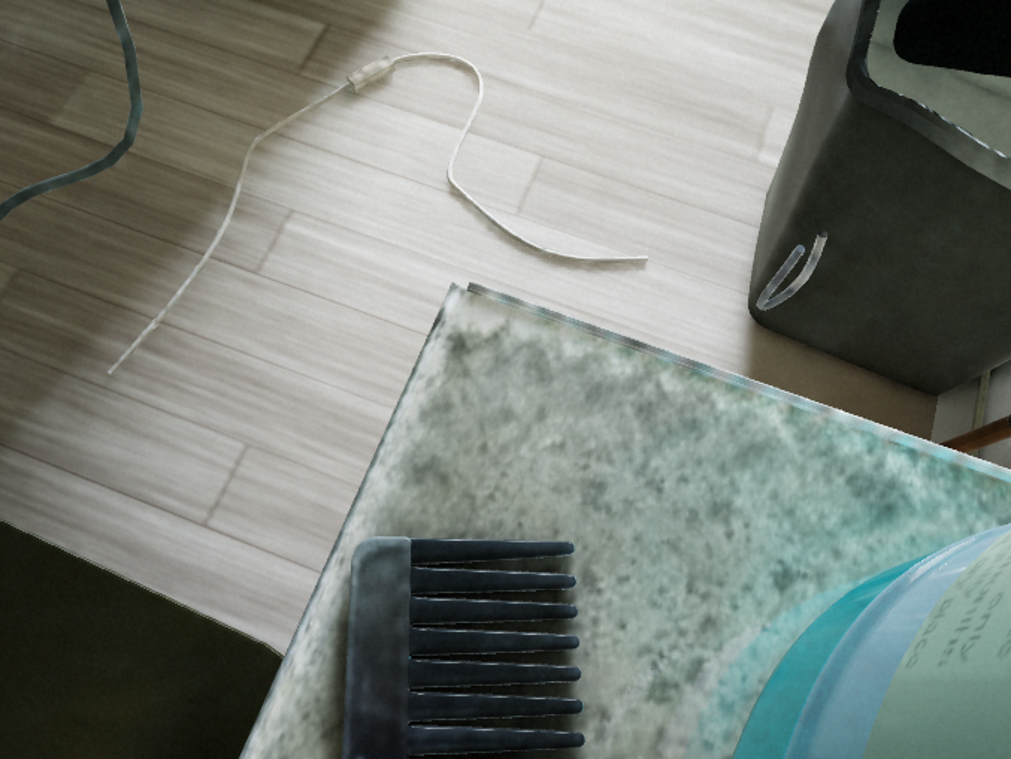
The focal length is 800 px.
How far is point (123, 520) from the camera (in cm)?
105.4
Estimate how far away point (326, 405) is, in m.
1.124
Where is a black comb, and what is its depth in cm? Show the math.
Pixel: (386, 572)
Opposite edges: (344, 698), (576, 698)
Span in pixels = 576 - 344 = 232 px
Physical span: about 5.9 cm
Distance from the camera = focal length * physical span / span in pixels = 800 * 5.9 / 232 = 20.3 cm
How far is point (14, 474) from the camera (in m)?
1.073
